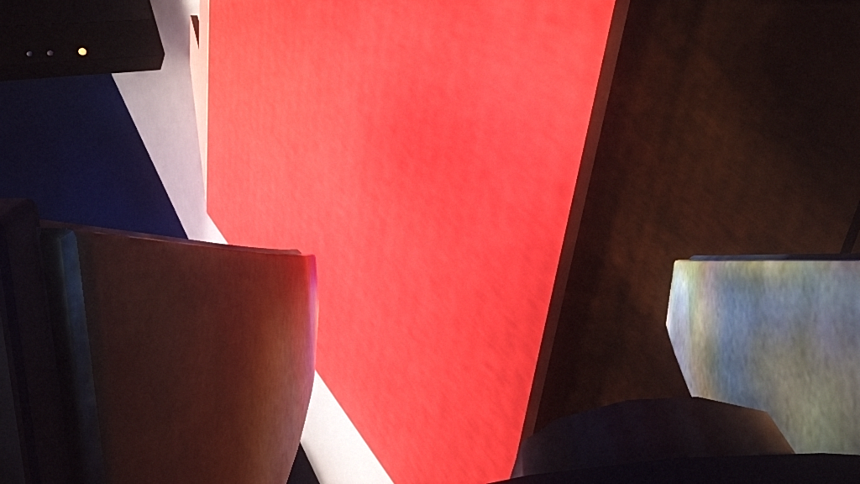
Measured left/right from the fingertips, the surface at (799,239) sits 62 millimeters to the right.
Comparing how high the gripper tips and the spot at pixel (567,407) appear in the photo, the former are higher.
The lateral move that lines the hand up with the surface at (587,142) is 14 millimeters to the right.
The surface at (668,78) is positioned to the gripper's right.
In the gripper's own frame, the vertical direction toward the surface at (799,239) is down.
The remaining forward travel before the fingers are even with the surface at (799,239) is 59 millimeters.
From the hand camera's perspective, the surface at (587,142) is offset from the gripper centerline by 16 millimeters up.
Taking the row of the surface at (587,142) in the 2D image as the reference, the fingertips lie below it.
